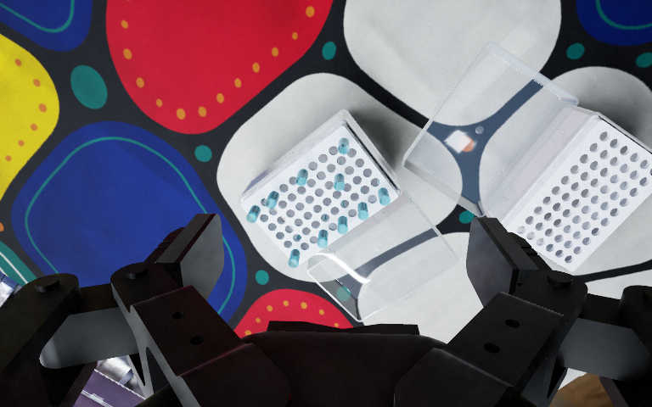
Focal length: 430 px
camera-to-white tip holder seen at 508,151 distance (centimeters) = 38.1
the surface at 589,91 depth value (centimeters) = 37.4
distance between the surface at 98,43 and the white tip holder seen at 508,151 (centimeters) = 37.6
